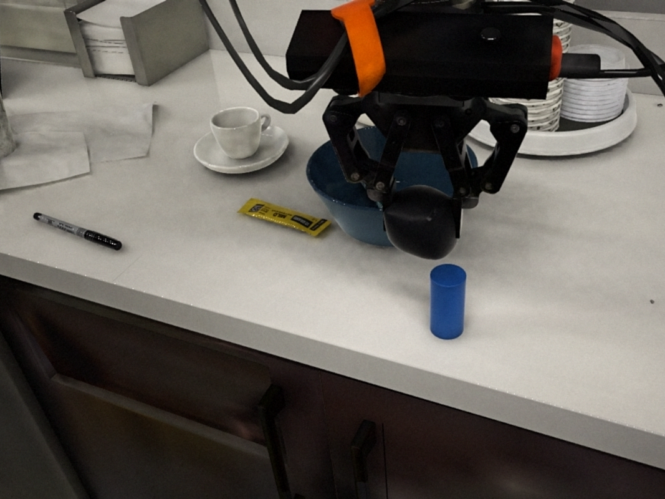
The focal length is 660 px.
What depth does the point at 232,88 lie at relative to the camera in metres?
1.042

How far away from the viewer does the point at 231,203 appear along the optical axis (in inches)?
30.33

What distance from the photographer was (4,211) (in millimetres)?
798

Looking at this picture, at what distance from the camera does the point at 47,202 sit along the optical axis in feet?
2.649

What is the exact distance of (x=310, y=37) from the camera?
1.141ft

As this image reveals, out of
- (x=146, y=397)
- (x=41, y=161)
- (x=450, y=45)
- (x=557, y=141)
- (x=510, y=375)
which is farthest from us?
(x=41, y=161)

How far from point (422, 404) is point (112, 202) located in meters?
0.448

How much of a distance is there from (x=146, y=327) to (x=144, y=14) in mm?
555

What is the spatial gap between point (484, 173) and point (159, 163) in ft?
1.715

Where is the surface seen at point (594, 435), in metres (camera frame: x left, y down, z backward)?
(-0.200, 0.142, -0.501)

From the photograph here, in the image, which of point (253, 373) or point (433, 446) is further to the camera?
point (253, 373)

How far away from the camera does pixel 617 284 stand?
60.3 cm

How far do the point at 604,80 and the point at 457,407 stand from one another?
46.8 cm

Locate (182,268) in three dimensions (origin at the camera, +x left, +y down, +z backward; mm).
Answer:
(153, 19, -679)

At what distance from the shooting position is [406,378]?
1.830ft

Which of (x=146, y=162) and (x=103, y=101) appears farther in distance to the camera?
(x=103, y=101)

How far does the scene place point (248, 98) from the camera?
1.005m
